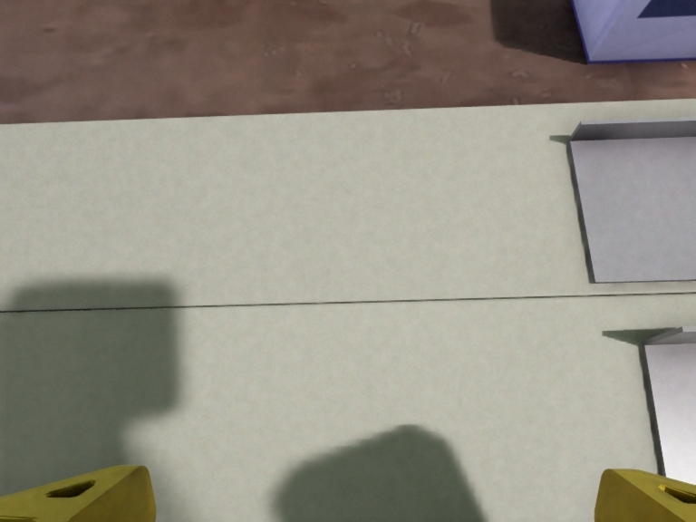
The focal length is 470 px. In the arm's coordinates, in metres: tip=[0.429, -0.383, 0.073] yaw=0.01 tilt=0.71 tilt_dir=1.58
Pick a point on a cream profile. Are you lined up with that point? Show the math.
Cream profile: at (462, 196)
Where the gripper would land, going straight down: (369, 475)
Gap right in the picture ≈ 0.034 m
Gap up in the picture ≈ 0.090 m
Picture right, in the arm's axes = (cos(yaw), sin(yaw)) = (cos(0.01), sin(0.01)) = (1.000, 0.010)
Picture up, in the arm's axes = (-sin(yaw), cos(yaw)) = (-0.010, 1.000)
Move = gap right × picture right + gap up × picture up = 0.034 × (1.000, 0.010) + 0.090 × (-0.010, 1.000) = (0.033, 0.090) m
Target = tip + move = (0.429, -0.383) + (0.033, 0.090) = (0.462, -0.293) m
Length of the move = √(0.033² + 0.090²) = 0.096 m
Lined up (within 0.02 m)? 0.096 ≥ 0.02, so no
